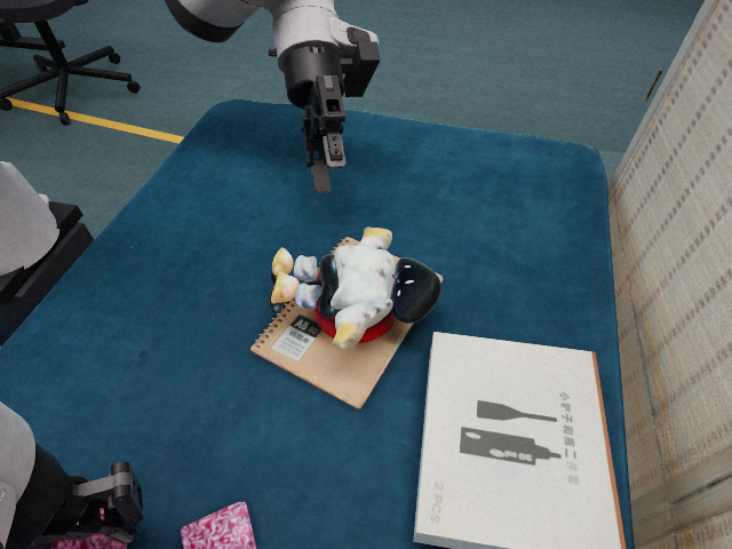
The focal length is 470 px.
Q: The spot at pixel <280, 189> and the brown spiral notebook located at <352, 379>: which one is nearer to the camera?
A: brown spiral notebook located at <352, 379>
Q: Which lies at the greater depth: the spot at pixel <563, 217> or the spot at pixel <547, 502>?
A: spot at pixel <563, 217>
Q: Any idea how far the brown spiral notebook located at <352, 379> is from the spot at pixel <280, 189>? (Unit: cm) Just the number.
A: 35.0
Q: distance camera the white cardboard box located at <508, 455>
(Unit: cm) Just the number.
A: 43.6
